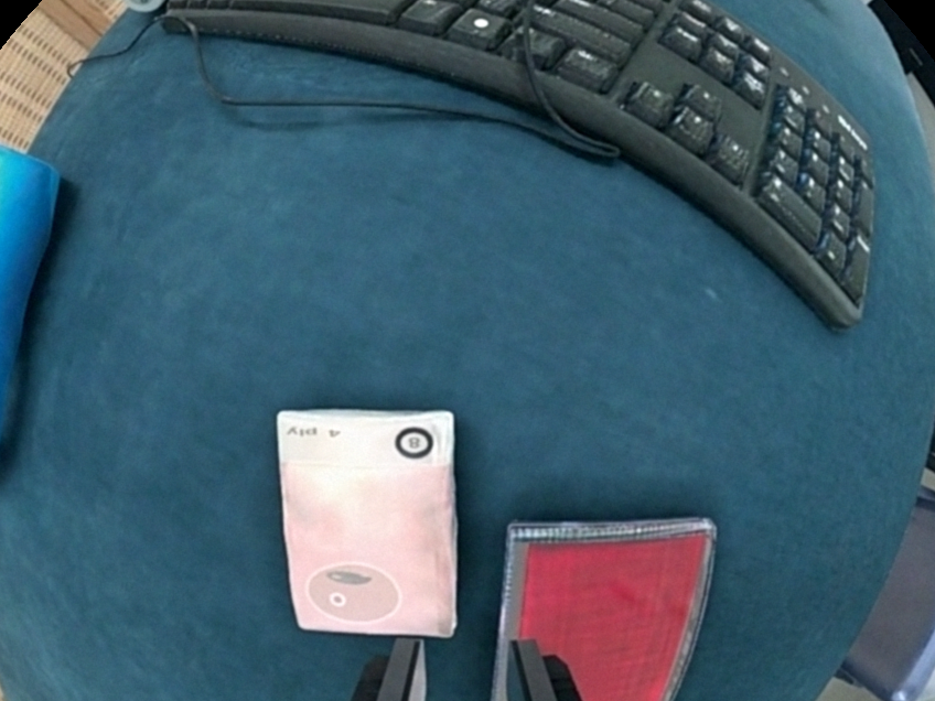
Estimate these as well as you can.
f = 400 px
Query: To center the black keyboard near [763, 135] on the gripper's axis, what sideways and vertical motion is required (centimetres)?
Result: 13.3 centimetres right; 19.0 centimetres up.
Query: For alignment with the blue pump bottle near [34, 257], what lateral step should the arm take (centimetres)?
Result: 23.6 centimetres left.
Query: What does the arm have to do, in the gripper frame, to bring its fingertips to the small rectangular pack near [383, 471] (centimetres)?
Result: 2.3 centimetres left; 5.2 centimetres up; 2.5 centimetres forward.
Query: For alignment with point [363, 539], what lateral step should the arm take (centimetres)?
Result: 3.0 centimetres left.
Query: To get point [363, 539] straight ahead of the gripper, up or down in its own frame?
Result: Up.
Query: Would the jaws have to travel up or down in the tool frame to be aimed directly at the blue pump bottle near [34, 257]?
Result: Up.
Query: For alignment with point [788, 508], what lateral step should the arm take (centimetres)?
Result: 14.7 centimetres right.
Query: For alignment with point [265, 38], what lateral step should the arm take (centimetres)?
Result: 10.1 centimetres left.
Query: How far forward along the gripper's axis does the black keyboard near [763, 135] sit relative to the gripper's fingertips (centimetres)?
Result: 3.3 centimetres.
